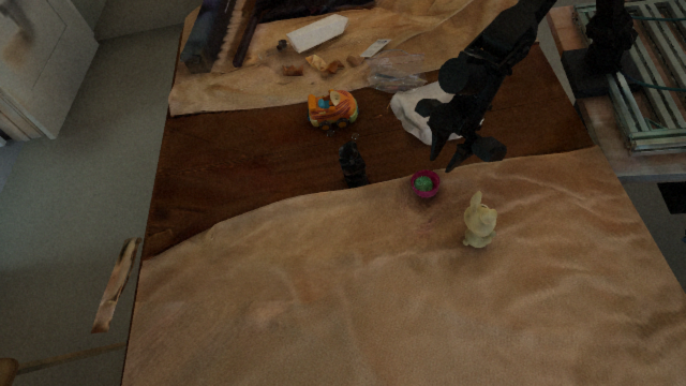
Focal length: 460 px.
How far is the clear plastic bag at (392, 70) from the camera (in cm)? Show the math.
Physical size ≈ 13.3 cm
Edge pixels: (370, 72), (423, 69)
Size in the image = sqrt((423 - 370)^2 + (72 - 69)^2) = 53 px
Depth = focal length * physical size / size in the image = 460 * 13.3 / 53 = 115.4 cm
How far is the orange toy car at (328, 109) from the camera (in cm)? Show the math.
Physical size ≈ 12.1 cm
Edge pixels: (307, 114), (356, 104)
Size in the image = sqrt((356 - 307)^2 + (114 - 104)^2) = 50 px
Depth = focal length * physical size / size in the image = 460 * 12.1 / 50 = 111.3 cm
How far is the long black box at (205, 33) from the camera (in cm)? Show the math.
Physical size ≈ 9.5 cm
Edge pixels: (191, 28), (222, 40)
Size in the image = sqrt((222 - 191)^2 + (40 - 28)^2) = 33 px
Depth = focal length * physical size / size in the image = 460 * 9.5 / 33 = 132.4 cm
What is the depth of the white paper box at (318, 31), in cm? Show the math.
Physical size ≈ 17.2 cm
Edge pixels: (291, 44), (348, 19)
Size in the image = sqrt((348 - 291)^2 + (44 - 19)^2) = 62 px
Depth = focal length * physical size / size in the image = 460 * 17.2 / 62 = 127.6 cm
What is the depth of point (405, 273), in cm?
87.1
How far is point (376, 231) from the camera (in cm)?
92.9
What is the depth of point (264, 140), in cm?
114.4
